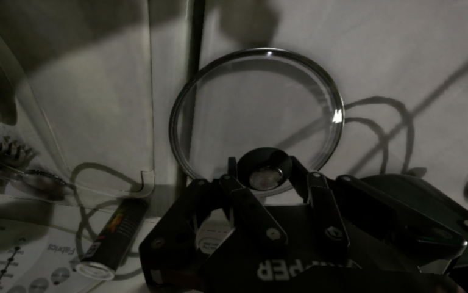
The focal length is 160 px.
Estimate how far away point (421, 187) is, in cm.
20.4
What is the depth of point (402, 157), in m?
0.22
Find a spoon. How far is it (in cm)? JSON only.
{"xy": [53, 185], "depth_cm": 23.0}
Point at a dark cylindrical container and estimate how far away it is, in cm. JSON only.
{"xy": [105, 252], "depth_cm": 19.0}
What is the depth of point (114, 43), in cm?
13.1
